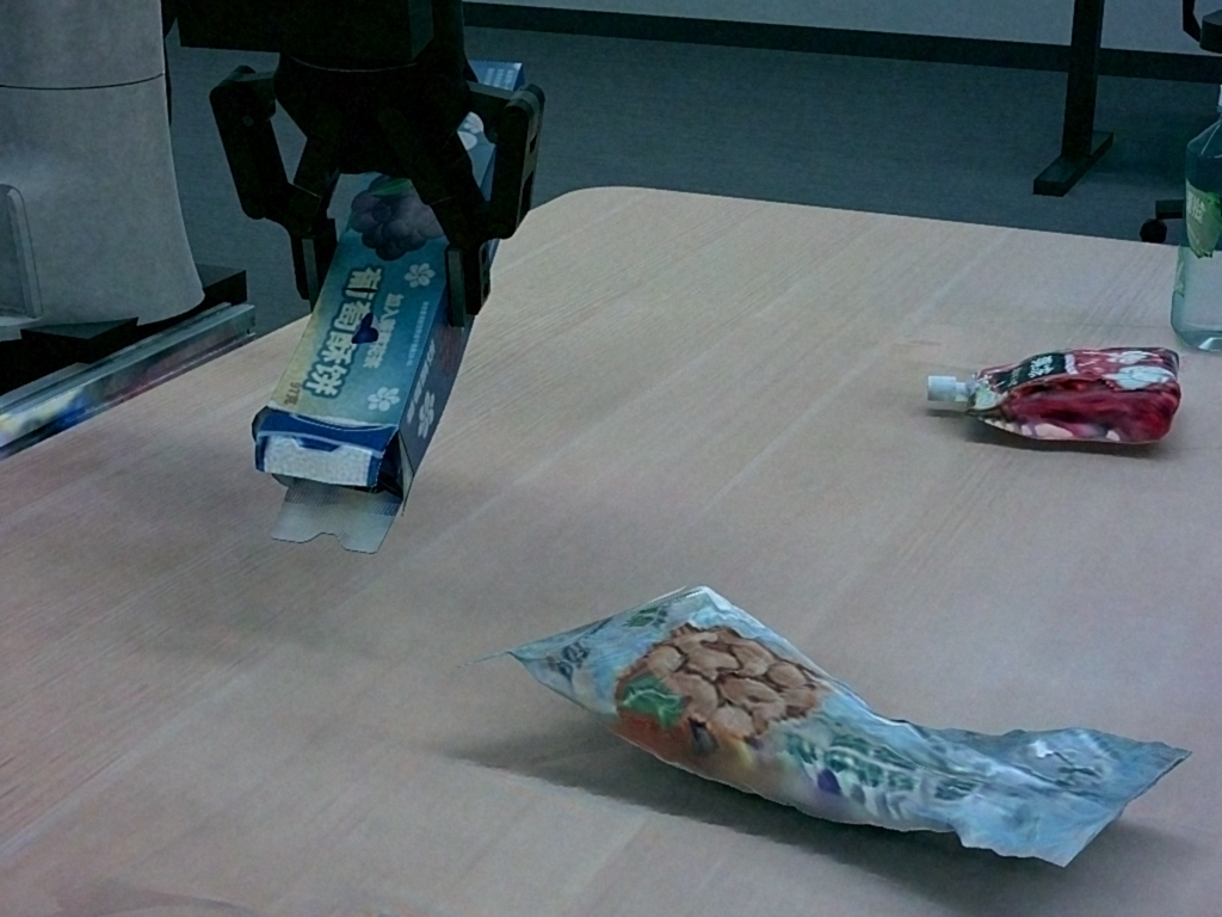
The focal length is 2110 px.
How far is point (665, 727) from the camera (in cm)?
74.1
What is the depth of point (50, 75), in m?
1.21
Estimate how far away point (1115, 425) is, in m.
1.10
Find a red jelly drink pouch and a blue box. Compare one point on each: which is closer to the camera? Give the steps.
Red jelly drink pouch: pixel (1140, 413), depth ~ 108.9 cm
Blue box: pixel (419, 357), depth ~ 86.1 cm
Depths: 86.1 < 108.9
Closer: blue box
